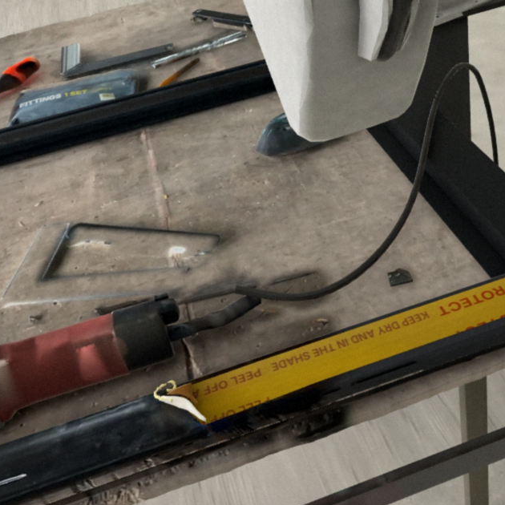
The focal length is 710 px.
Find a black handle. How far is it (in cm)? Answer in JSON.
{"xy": [223, 20], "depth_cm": 128.4}
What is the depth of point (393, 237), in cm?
70.3
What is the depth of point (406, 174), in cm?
83.3
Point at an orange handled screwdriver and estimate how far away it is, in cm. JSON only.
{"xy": [15, 78], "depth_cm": 119.2}
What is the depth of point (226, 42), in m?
1.226
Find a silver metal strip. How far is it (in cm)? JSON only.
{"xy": [200, 49], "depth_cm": 122.2}
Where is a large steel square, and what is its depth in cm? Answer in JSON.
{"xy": [68, 55], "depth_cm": 125.9}
